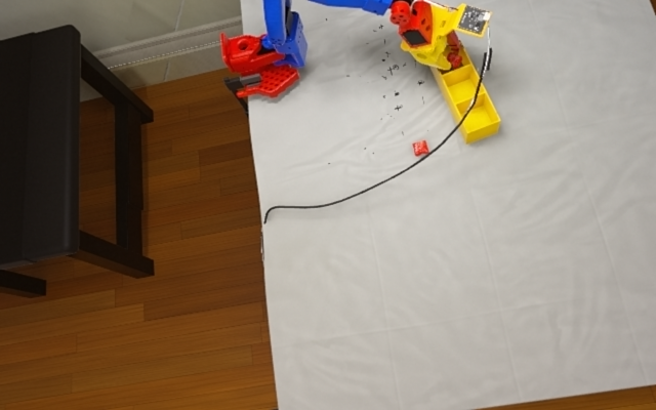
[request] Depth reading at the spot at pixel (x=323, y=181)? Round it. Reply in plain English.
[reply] The camera's distance to the spot at pixel (x=323, y=181) comes out to 83 centimetres.
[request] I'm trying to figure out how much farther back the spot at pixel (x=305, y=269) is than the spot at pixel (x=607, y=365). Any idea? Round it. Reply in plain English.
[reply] The distance from the camera to the spot at pixel (x=305, y=269) exceeds that to the spot at pixel (x=607, y=365) by 11 centimetres.
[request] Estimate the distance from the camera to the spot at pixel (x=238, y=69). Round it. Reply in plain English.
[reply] From the viewpoint of this photo, the spot at pixel (x=238, y=69) is 84 centimetres away.
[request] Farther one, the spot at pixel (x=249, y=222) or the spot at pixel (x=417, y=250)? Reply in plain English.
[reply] For the spot at pixel (x=249, y=222) versus the spot at pixel (x=417, y=250), the deeper object is the spot at pixel (x=249, y=222).
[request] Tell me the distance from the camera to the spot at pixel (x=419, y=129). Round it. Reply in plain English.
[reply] The image puts the spot at pixel (x=419, y=129) at a depth of 82 centimetres.
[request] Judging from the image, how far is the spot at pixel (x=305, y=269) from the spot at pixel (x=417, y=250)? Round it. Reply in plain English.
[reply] The distance of the spot at pixel (x=305, y=269) from the spot at pixel (x=417, y=250) is about 16 centimetres.
